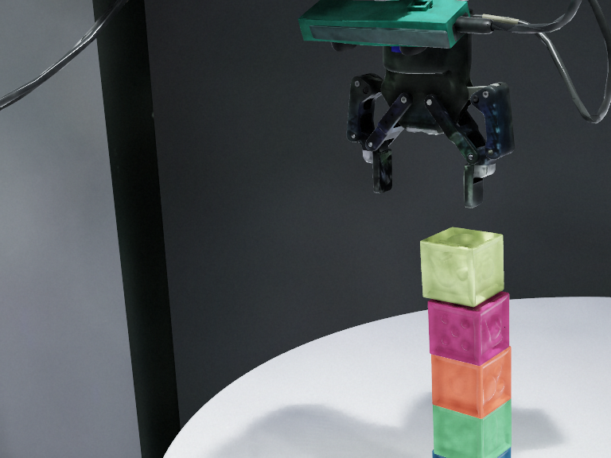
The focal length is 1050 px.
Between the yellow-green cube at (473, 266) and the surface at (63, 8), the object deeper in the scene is the surface at (63, 8).
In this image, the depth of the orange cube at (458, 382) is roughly 0.95 m.
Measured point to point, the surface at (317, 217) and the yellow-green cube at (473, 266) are 1.08 m apart.
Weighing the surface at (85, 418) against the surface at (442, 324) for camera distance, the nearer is the surface at (442, 324).
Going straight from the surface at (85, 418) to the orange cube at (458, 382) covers 1.29 m.
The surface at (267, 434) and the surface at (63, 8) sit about 1.06 m from each other.
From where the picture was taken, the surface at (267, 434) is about 1.17 m away.
